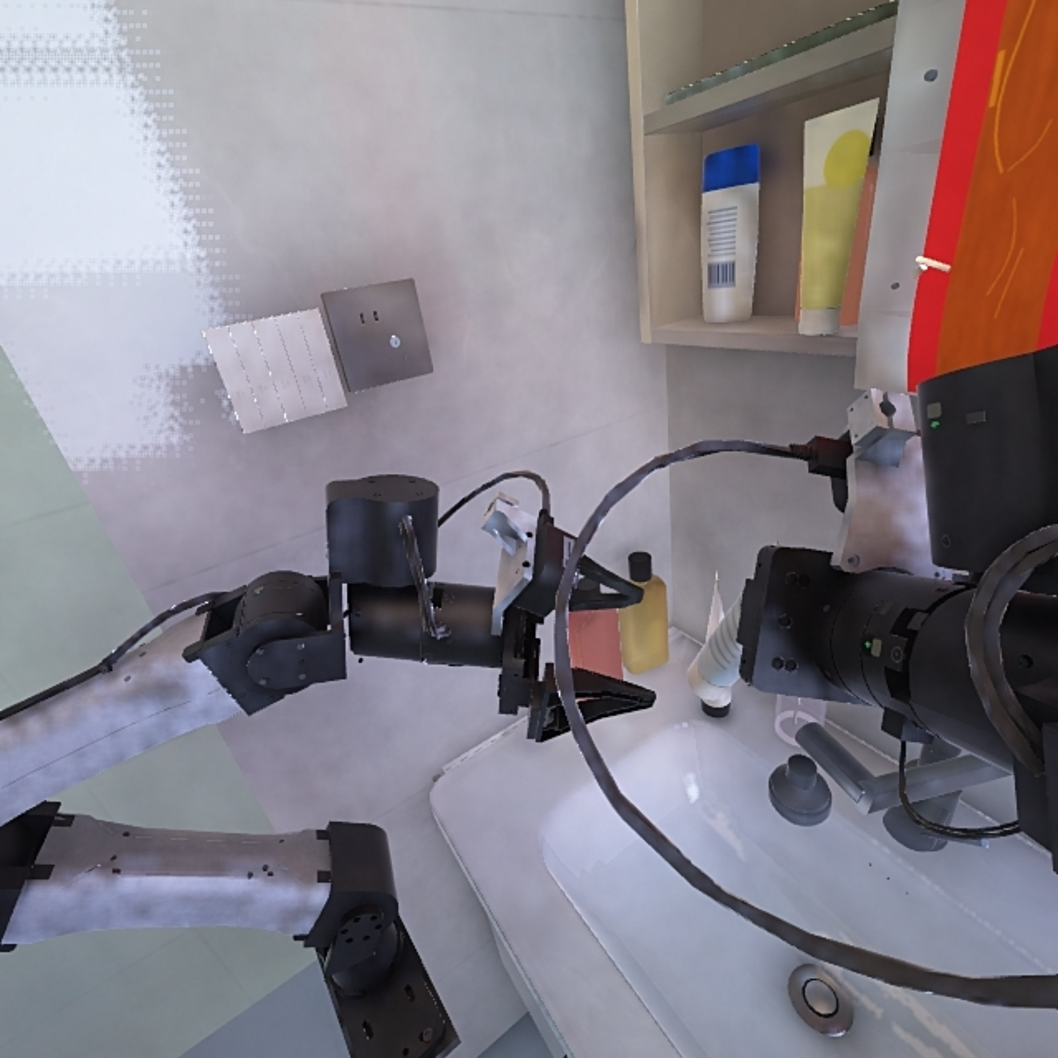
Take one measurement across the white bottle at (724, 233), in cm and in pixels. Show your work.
True span: about 5.4 cm
Edge pixels: (700, 233), (756, 233)
Apparent span = 756 - 700 = 56 px
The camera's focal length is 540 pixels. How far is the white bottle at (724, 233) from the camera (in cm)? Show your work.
Depth = focal length * true span / apparent span = 540 * 5.4 / 56 = 52.1 cm
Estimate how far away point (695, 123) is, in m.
0.501
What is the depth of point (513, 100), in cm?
51.0
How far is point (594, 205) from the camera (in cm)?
59.0
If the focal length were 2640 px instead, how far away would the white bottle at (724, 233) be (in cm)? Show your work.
Depth = focal length * true span / apparent span = 2640 * 5.4 / 56 = 254.6 cm
